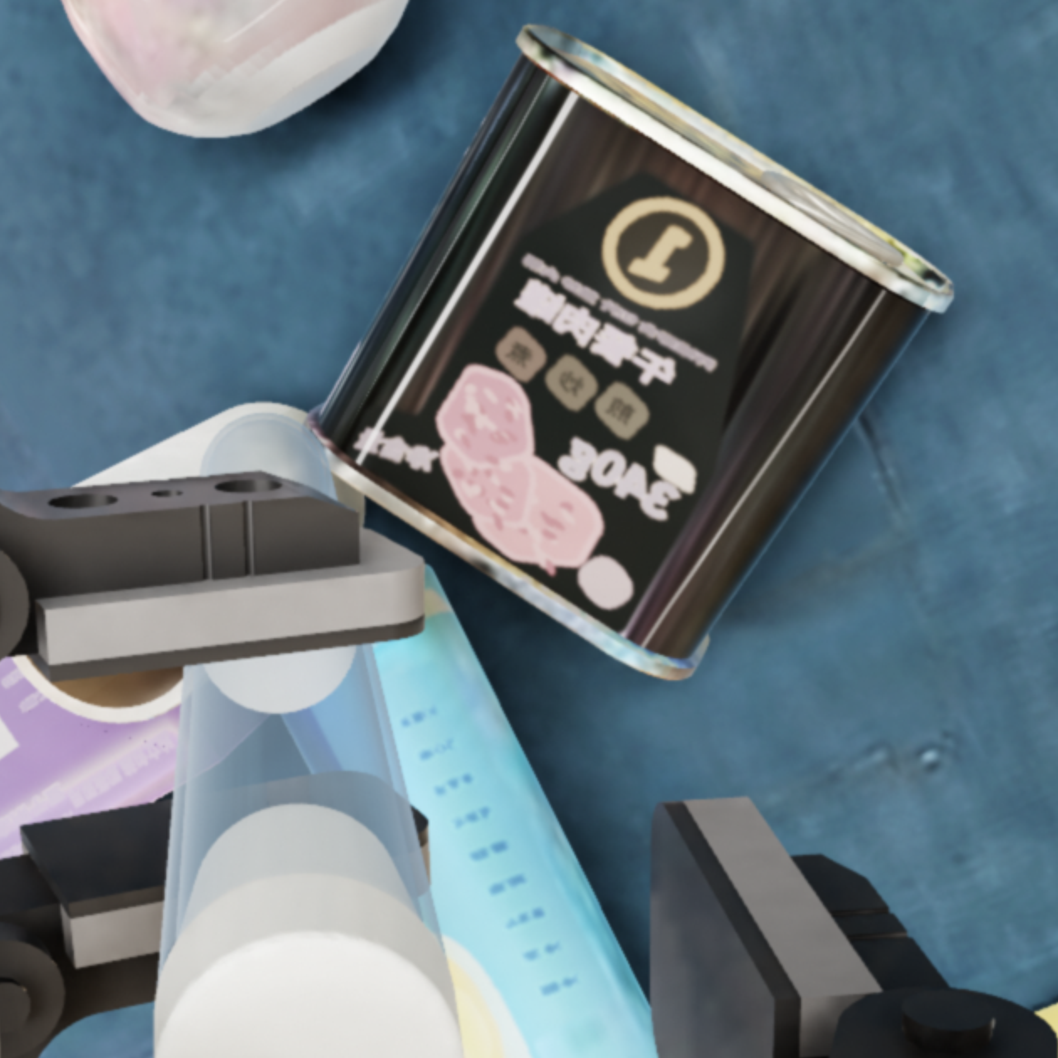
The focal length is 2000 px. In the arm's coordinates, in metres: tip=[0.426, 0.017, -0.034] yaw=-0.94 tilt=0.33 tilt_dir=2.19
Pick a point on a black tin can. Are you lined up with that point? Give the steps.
Black tin can: pixel (686, 355)
Going straight down, the gripper lands at: (346, 924)
Gap right in the picture: about -0.007 m, ignoring height (the point only appears right of the landing spot because of the viewpoint)
Gap up in the picture: about 0.010 m
Picture right, in the arm's axes = (cos(yaw), sin(yaw)) = (cos(-0.94), sin(-0.94)) = (0.590, -0.808)
Picture up, in the arm's axes = (-sin(yaw), cos(yaw)) = (0.808, 0.590)
Move = gap right * picture right + gap up * picture up = -0.007 * (0.590, -0.808) + 0.010 * (0.808, 0.590) = (0.004, 0.012) m
Target = tip + move = (0.426, 0.017) + (0.004, 0.012) = (0.430, 0.029) m
Length of the move = sqrt(0.004^2 + 0.012^2) = 0.013 m
Lined up (within 0.02 m)? 0.013 < 0.02, so yes
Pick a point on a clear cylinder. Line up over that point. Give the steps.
Clear cylinder: pixel (323, 736)
Going straight down, the gripper lands at: (346, 924)
Gap right in the picture: about -0.004 m
Gap up in the picture: about 0.013 m
Picture right, in the arm's axes = (cos(yaw), sin(yaw)) = (cos(-0.94), sin(-0.94)) = (0.590, -0.808)
Picture up, in the arm's axes = (-sin(yaw), cos(yaw)) = (0.808, 0.590)
Move = gap right * picture right + gap up * picture up = -0.004 * (0.590, -0.808) + 0.013 * (0.808, 0.590) = (0.008, 0.011) m
Target = tip + move = (0.426, 0.017) + (0.008, 0.011) = (0.434, 0.028) m
Length of the move = sqrt(0.008^2 + 0.011^2) = 0.014 m
Lined up to begin with (within 0.02 m)? 0.014 < 0.02, so yes
